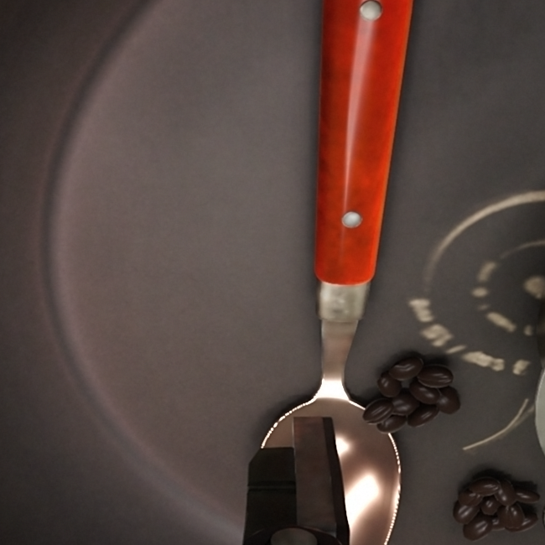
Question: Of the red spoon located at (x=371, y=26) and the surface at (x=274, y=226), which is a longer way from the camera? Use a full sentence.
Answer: Of the red spoon located at (x=371, y=26) and the surface at (x=274, y=226), the one farther from the camera is the surface at (x=274, y=226).

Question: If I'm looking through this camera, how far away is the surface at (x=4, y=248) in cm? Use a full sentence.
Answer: The surface at (x=4, y=248) is at a depth of 23.7 centimeters.

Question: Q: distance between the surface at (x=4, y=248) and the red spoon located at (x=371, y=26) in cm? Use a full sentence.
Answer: Between the surface at (x=4, y=248) and the red spoon located at (x=371, y=26), the distance is 10.4 centimeters.

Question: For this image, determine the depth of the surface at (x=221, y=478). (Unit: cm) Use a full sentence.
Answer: Along the camera's viewing axis, the surface at (x=221, y=478) is 29.8 centimeters out.

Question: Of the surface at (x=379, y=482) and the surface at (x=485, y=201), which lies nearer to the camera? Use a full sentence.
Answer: Out of the surface at (x=379, y=482) and the surface at (x=485, y=201), closest to the camera is the surface at (x=485, y=201).

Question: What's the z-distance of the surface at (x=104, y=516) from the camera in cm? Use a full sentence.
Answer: The surface at (x=104, y=516) lies at roughly 29.0 centimeters from the camera.

